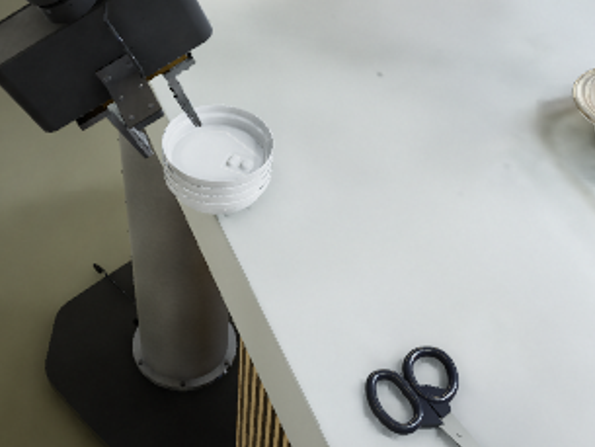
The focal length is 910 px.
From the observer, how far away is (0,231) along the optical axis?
2.084 meters

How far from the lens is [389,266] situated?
0.733 m

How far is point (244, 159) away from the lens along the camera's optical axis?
0.765 metres

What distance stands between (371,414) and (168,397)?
119.9 centimetres

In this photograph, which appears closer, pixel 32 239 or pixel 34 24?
pixel 34 24

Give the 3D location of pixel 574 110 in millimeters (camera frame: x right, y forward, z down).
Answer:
(265, 880, -109)

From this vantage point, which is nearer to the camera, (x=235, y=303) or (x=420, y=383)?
(x=420, y=383)

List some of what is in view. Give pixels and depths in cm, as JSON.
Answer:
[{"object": "white cup lid", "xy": [219, 153], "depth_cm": 76.7}, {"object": "black scissors", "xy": [428, 399], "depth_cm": 64.3}]

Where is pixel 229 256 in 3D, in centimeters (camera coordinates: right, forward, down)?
(-5.6, 74.4, 2.7)

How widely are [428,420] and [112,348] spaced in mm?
1308

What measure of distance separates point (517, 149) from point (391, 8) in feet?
0.774

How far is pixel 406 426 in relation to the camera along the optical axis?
24.66 inches

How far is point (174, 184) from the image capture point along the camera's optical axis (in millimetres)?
744

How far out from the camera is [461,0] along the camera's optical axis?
3.259 ft

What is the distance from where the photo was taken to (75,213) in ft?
7.011

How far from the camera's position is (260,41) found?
36.30 inches

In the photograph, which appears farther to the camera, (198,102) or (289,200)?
(198,102)

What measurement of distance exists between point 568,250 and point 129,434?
117.0 centimetres
